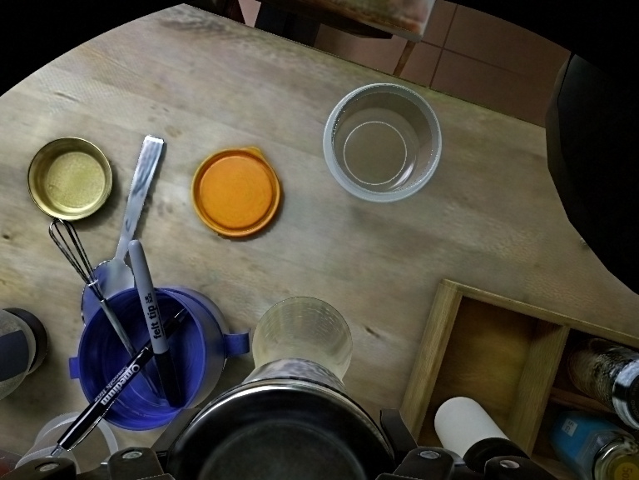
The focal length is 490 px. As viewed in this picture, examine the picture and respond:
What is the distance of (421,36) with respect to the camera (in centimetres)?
50.4

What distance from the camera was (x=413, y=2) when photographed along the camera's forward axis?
50.1 centimetres

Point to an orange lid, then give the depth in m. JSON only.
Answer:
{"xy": [242, 198], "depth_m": 0.449}

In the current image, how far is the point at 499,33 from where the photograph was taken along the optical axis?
1353mm

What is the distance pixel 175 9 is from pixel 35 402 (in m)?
0.381

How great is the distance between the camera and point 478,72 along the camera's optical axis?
1354mm

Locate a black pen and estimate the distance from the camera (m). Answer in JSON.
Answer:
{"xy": [147, 352], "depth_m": 0.390}

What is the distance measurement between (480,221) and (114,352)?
0.344 meters

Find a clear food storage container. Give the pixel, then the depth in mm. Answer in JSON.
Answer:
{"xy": [369, 167], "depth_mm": 451}

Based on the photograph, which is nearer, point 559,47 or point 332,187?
point 332,187

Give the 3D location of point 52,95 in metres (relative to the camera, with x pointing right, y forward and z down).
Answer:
(-0.243, 0.450, -0.132)

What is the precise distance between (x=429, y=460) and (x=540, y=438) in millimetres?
392

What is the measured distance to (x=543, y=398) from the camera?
1.330ft

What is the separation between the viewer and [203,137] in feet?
1.483

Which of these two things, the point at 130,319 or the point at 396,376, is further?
the point at 396,376

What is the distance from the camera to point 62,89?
1.476ft

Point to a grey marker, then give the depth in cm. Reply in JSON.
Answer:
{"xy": [169, 383], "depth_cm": 39.2}

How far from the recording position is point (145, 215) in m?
0.452

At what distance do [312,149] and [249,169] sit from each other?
0.199 feet

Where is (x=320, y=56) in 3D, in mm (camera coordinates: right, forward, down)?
(1, 452, -168)

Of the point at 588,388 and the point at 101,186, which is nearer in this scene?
the point at 588,388

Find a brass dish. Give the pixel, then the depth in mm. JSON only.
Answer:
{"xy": [78, 181], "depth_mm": 448}
